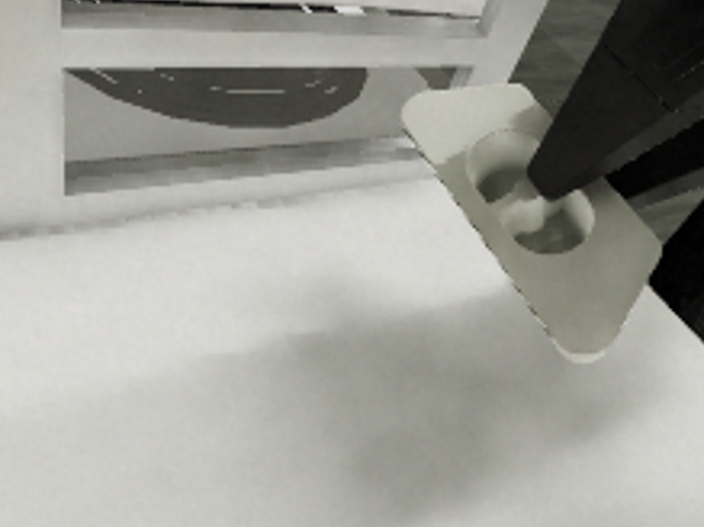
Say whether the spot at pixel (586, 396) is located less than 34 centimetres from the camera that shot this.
yep
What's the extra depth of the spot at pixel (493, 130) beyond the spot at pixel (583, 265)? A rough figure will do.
3 centimetres
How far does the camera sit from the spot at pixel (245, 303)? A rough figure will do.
21 centimetres
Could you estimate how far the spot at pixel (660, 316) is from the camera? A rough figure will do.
27 centimetres
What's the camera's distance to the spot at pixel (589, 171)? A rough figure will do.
16 centimetres
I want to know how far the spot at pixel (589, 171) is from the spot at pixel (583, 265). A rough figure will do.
2 centimetres
